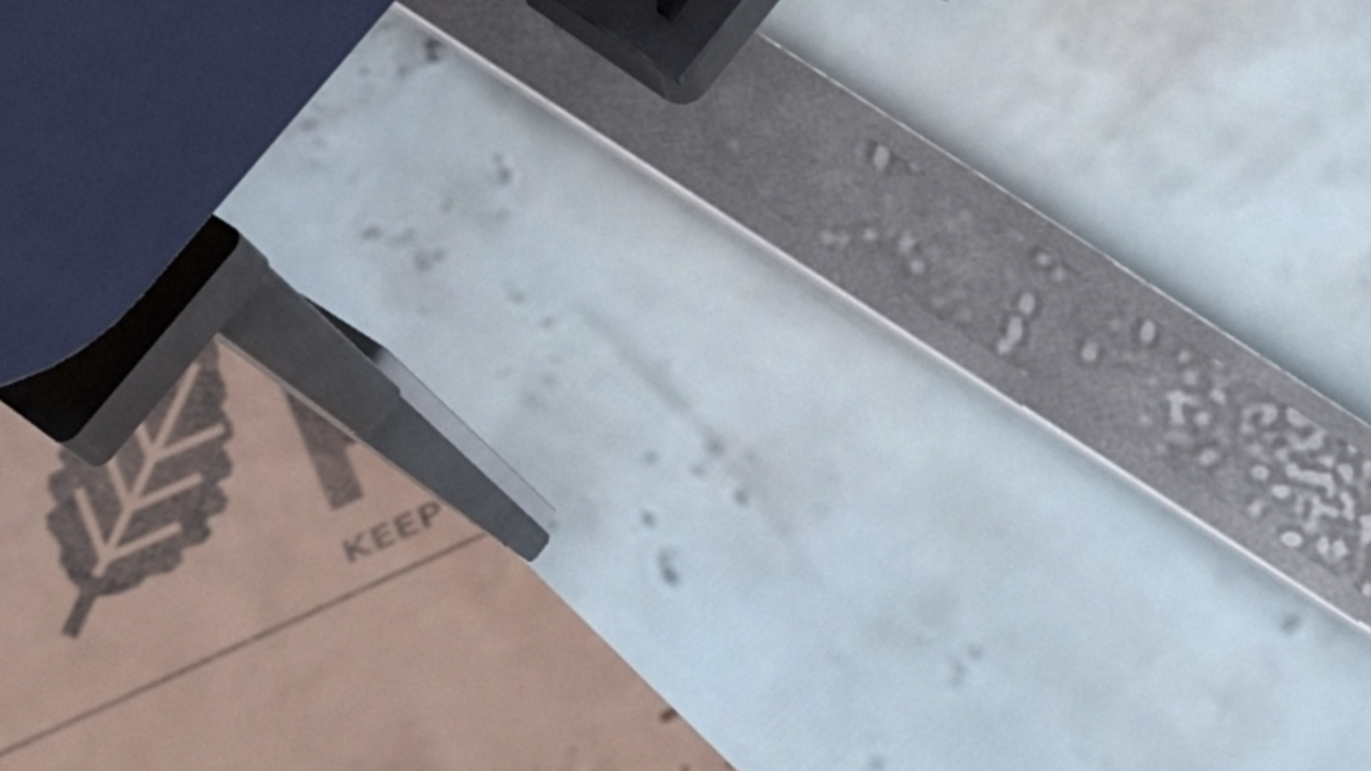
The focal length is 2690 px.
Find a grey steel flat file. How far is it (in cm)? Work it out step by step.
Position in the image: (762, 147)
Edges: (1099, 466), (1197, 314)
Size in pixels = sqrt((1197 - 1099)^2 + (466 - 314)^2) = 181 px
Physical size: about 2.8 cm
Depth = focal length * physical size / size in pixels = 2690 * 2.8 / 181 = 41.6 cm
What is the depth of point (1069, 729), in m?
0.392
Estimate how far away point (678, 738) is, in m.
0.854
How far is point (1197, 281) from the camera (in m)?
0.416
